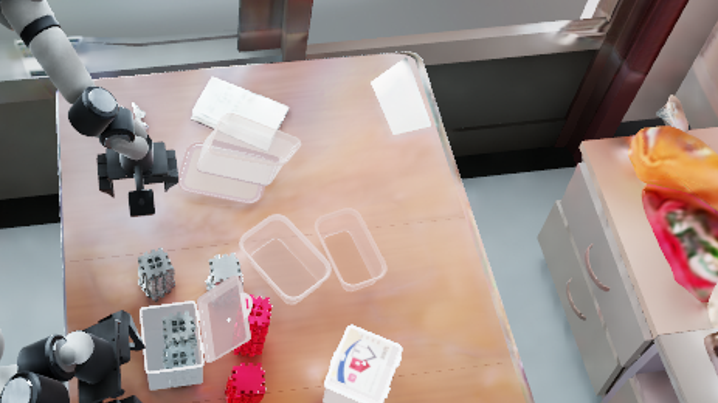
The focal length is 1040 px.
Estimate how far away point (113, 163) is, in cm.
176.1
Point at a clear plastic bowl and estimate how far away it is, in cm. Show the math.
Location: (279, 268)
Edges: (255, 225), (314, 290)
Apparent size = √((314 - 255)² + (290 - 225)²) = 88 px
Real size ≈ 17.2 cm
Distance = focal length × real size / apparent size = 1040 × 17.2 / 88 = 203.3 cm
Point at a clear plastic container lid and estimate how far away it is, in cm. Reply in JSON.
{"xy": [188, 177], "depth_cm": 209.6}
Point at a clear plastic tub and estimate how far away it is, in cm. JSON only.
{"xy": [349, 267], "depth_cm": 197.7}
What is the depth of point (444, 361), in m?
1.865
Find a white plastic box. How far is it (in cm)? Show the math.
Location: (351, 385)
Edges: (330, 361), (389, 385)
Apparent size = √((389 - 330)² + (385 - 361)²) = 64 px
Real size ≈ 10.6 cm
Distance = focal length × real size / apparent size = 1040 × 10.6 / 64 = 172.2 cm
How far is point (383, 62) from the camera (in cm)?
229.4
